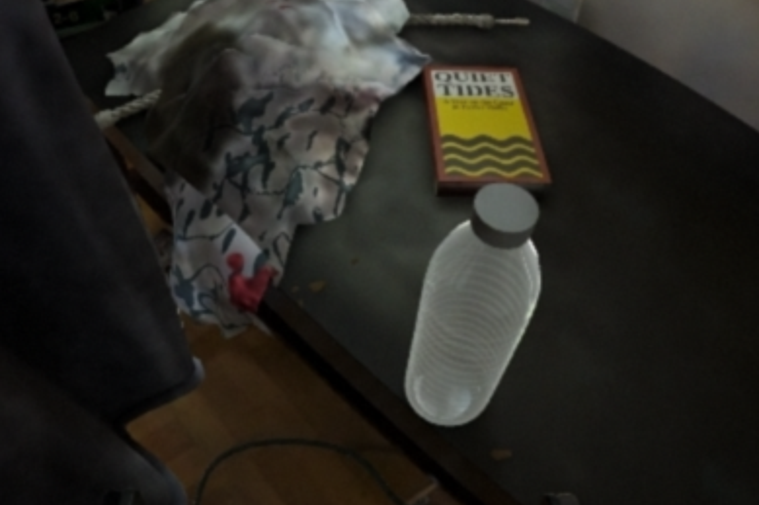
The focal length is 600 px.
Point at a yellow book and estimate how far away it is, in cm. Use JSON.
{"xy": [492, 133], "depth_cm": 56.4}
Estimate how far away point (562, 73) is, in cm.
67.1
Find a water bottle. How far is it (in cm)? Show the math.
Pixel: (467, 361)
Opposite edges: (419, 311), (516, 343)
Apparent span = sqrt((516 - 419)^2 + (343 - 311)^2) = 102 px
True span: about 5.6 cm
Distance from the camera = focal length * true span / apparent span = 600 * 5.6 / 102 = 32.9 cm
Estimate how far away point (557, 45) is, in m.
0.710
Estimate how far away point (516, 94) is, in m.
0.605
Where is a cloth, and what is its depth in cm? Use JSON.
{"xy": [235, 164], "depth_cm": 52.1}
